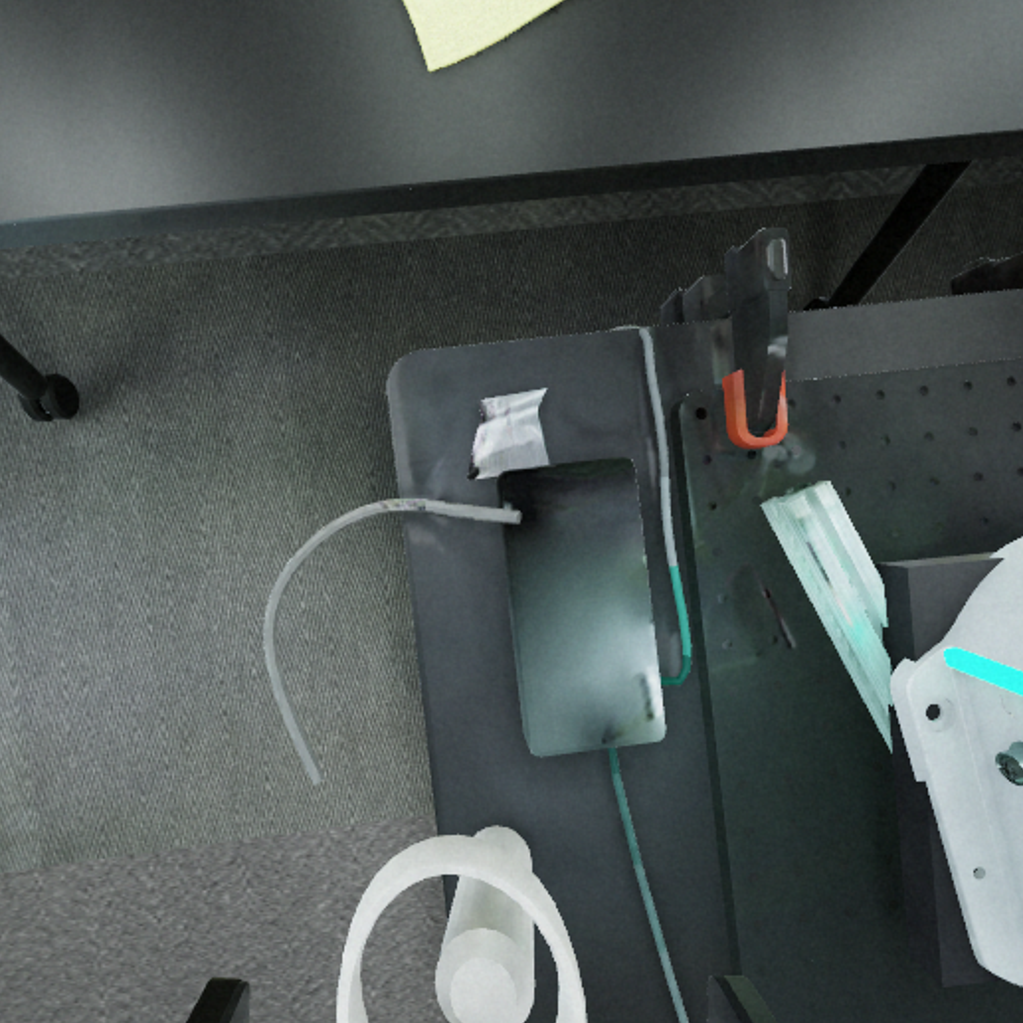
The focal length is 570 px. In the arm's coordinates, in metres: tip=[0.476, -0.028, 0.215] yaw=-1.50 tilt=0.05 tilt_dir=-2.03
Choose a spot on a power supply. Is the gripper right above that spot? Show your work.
Power supply: pixel (547, 572)
Spot straight below the gripper: (452, 687)
Offset right in the picture ≈ 0.048 m
Offset up in the picture ≈ 0.066 m
Picture right, in the arm's axes = (cos(yaw), sin(yaw)) = (cos(-1.50), sin(-1.50)) = (0.071, -0.997)
Picture up, in the arm's axes = (-sin(yaw), cos(yaw)) = (0.997, 0.071)
Move = offset right * picture right + offset up * picture up = 0.048 * (0.071, -0.997) + 0.066 * (0.997, 0.071) = (0.069, -0.043) m
New position = tip + move = (0.476, -0.028) + (0.069, -0.043) = (0.545, -0.071) m
Length of the move = sqrt(0.069^2 + (-0.043)^2) = 0.081 m
Lined up (within 0.02 m)? 0.081 >= 0.02, so no
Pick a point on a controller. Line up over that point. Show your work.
Controller: pixel (483, 958)
Spot straight below the gripper: (452, 687)
Offset right in the picture ≈ 0.009 m
Offset up in the picture ≈ -0.061 m
Picture right, in the arm's axes = (cos(yaw), sin(yaw)) = (cos(-1.50), sin(-1.50)) = (0.071, -0.997)
Picture up, in the arm's axes = (-sin(yaw), cos(yaw)) = (0.997, 0.071)
Move = offset right * picture right + offset up * picture up = 0.009 * (0.071, -0.997) + (-0.061) * (0.997, 0.071) = (-0.060, -0.013) m
New position = tip + move = (0.476, -0.028) + (-0.060, -0.013) = (0.416, -0.041) m
Length of the move = sqrt((-0.060)^2 + (-0.013)^2) = 0.061 m
Already lined up (within 0.02 m)? 0.061 >= 0.02, so no
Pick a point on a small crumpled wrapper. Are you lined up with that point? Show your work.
Small crumpled wrapper: pixel (513, 420)
Spot straight below the gripper: (452, 687)
Offset right in the picture ≈ 0.033 m
Offset up in the picture ≈ 0.147 m
Picture right, in the arm's axes = (cos(yaw), sin(yaw)) = (cos(-1.50), sin(-1.50)) = (0.071, -0.997)
Picture up, in the arm's axes = (-sin(yaw), cos(yaw)) = (0.997, 0.071)
Move = offset right * picture right + offset up * picture up = 0.033 * (0.071, -0.997) + 0.147 * (0.997, 0.071) = (0.149, -0.022) m
New position = tip + move = (0.476, -0.028) + (0.149, -0.022) = (0.625, -0.050) m
Length of the move = sqrt(0.149^2 + (-0.022)^2) = 0.151 m
Lined up (within 0.02 m)? 0.151 >= 0.02, so no
